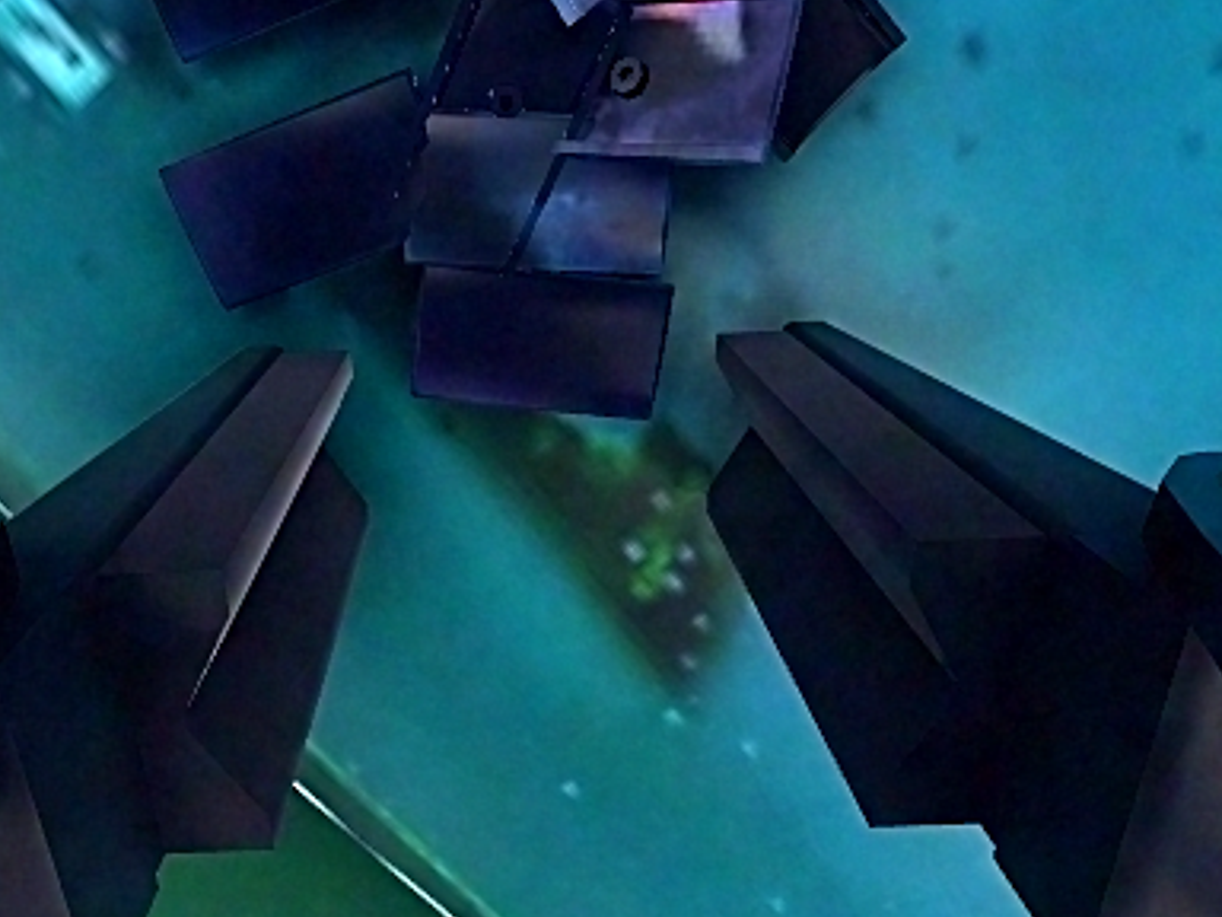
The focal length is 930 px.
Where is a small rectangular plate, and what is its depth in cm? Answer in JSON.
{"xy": [593, 332], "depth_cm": 10.2}
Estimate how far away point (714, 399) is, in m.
0.109
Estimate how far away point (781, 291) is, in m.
0.104
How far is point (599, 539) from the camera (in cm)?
11.6
